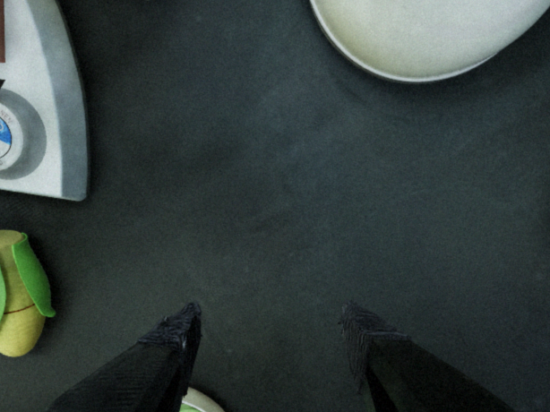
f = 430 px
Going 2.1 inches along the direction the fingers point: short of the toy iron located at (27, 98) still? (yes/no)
Yes
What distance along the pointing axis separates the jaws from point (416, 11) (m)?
Point (416, 11): 0.085 meters.
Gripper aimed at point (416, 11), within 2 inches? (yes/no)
No
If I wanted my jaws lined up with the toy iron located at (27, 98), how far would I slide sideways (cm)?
That's 12.0 centimeters left.
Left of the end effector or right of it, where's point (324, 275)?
Right, I think.
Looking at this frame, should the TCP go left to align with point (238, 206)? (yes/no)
Yes
